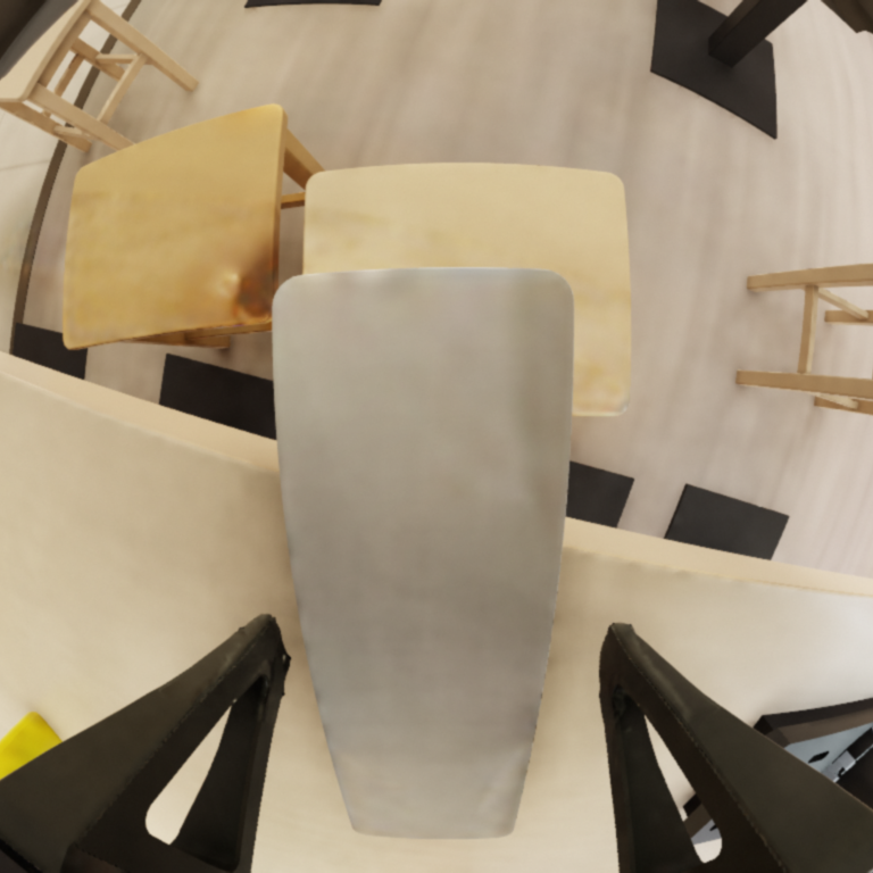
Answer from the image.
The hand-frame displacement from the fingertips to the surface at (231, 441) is 57 mm left, 35 mm up and 33 mm forward.
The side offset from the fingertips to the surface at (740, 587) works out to 88 mm right.
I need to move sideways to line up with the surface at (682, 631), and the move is 70 mm right.
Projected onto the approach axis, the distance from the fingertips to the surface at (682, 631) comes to 11 mm.
